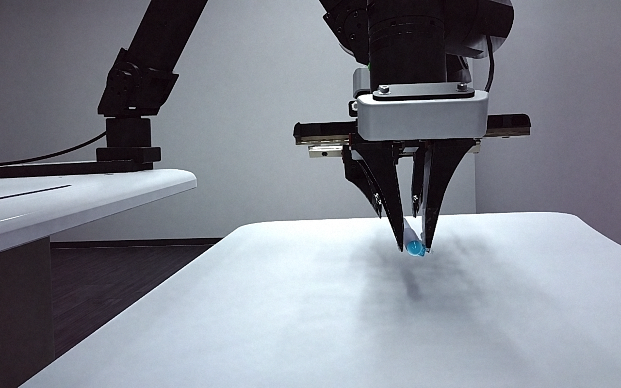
what depth is the pen cap located at <416, 246> at
In centimeters, please. Answer: 38.4 cm.
Length of the straight line joining the spot at <376, 377> and the pen cap located at <416, 246> (centimeters)? Answer: Around 11.7 cm.
Could you tell me how far apart the spot at <551, 47> and the spot at <591, 142> really are (centimeters)? Answer: The distance is about 51.3 cm.
What depth would a depth sensor at the camera report for the spot at <376, 377> (centimeters)? Answer: About 29.1 cm from the camera.
In terms of distance from the camera, does the spot at <591, 142> exceed the spot at <379, 331>? (Y/N) Answer: Y.
is the spot at <594, 133> closer than 200 cm to the camera
(Y/N) Answer: Y.
So how far away from us is the spot at <551, 47> in this picture (centimeters)? Answer: Maybe 195.7 cm.
Estimate depth: the spot at <280, 320>. In centimeters, please. Answer: The camera is 38.8 cm from the spot at <280, 320>.
